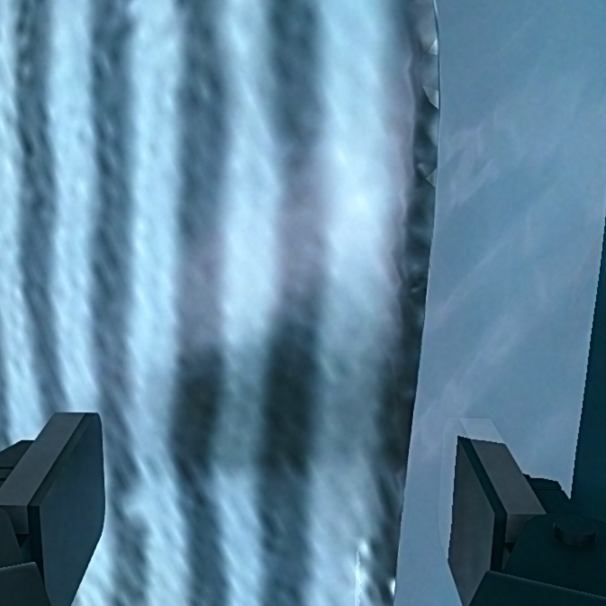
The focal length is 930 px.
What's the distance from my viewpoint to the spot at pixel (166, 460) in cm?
17.0 cm

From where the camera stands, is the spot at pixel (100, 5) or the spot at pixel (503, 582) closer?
the spot at pixel (503, 582)

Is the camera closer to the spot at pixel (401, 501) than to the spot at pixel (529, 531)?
no

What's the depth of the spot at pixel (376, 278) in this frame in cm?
13.8 cm

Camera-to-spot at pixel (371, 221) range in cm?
13.6 cm

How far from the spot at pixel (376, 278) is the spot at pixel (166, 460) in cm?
5.9 cm

